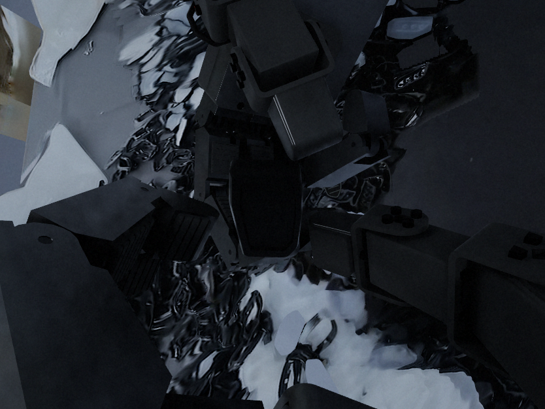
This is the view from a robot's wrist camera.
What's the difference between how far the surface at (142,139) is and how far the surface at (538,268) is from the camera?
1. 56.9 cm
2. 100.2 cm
1

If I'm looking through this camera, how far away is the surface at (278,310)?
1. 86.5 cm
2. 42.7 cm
2

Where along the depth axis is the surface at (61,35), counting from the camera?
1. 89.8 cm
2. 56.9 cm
1

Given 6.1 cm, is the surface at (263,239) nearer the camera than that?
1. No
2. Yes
1

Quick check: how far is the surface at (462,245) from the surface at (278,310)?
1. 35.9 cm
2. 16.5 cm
1

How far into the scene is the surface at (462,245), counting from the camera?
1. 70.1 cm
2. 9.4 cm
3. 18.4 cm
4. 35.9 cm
2

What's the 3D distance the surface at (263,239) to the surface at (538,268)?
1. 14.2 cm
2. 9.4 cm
2

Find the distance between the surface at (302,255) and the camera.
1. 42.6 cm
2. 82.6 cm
1

